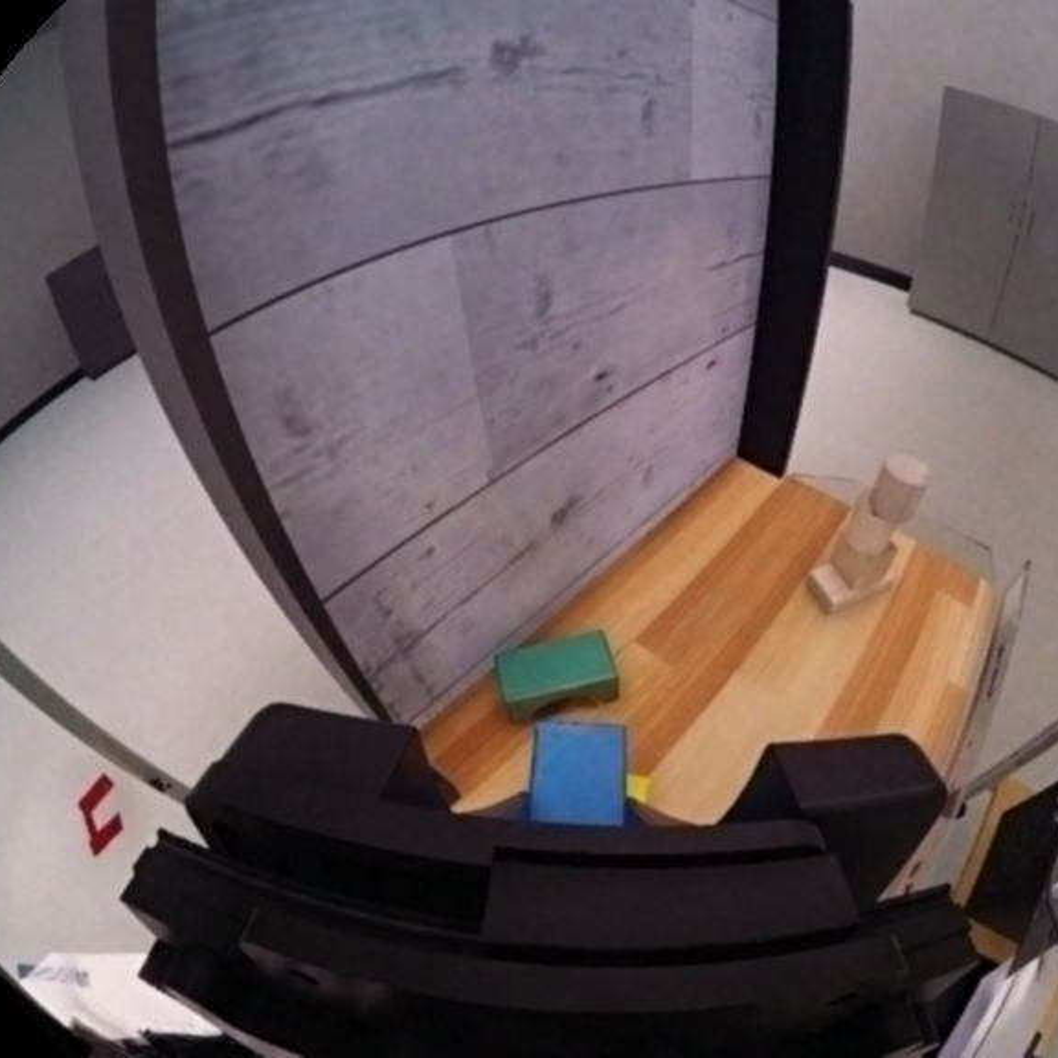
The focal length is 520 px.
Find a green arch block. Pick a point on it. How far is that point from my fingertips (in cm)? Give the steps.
Where the fingertips would meet: at (573, 804), depth ≈ 14.5 cm
Green arch block: at (562, 675), depth ≈ 25.3 cm
Ahead = object depth - fingertip depth = 25.3 - 14.5 = 10.8 cm
Right of the fingertips ≈ -0.9 cm
Down from the fingertips ≈ -1.2 cm
Straight-line distance = √(ahead² + right² + down²) = √(10.8² + (-0.9)² + (-1.2)²) = 10.9 cm
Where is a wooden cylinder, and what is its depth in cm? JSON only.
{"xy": [895, 502], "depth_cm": 24.7}
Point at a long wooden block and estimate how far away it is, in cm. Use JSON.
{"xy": [831, 601], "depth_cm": 29.5}
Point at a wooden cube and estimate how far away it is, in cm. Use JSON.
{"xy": [847, 557], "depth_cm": 29.4}
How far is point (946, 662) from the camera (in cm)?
27.1
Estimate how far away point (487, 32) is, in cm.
10.6
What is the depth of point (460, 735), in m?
0.259
